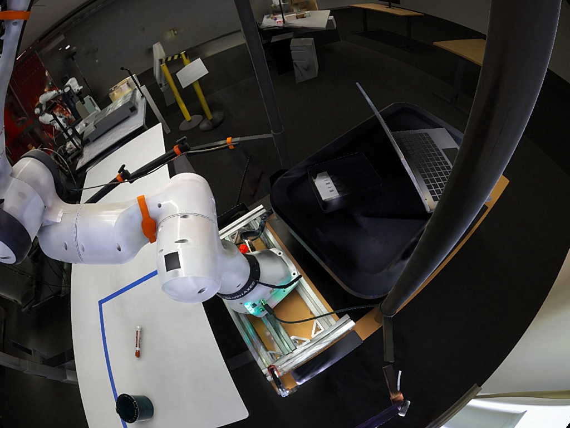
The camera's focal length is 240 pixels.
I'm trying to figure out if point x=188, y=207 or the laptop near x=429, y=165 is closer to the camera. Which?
point x=188, y=207
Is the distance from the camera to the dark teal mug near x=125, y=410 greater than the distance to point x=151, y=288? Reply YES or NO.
NO
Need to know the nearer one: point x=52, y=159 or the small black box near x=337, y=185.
point x=52, y=159
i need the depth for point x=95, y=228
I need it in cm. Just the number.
30.1
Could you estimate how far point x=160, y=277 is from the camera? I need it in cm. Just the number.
32.1
